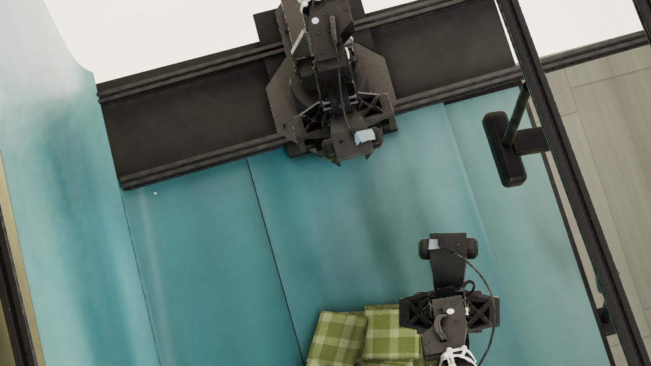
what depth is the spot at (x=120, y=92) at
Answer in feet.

10.4

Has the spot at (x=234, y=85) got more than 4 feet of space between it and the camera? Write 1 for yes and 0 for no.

1

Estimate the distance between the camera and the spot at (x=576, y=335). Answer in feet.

9.7

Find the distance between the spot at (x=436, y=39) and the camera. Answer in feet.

10.4

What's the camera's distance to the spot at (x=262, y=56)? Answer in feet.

10.4

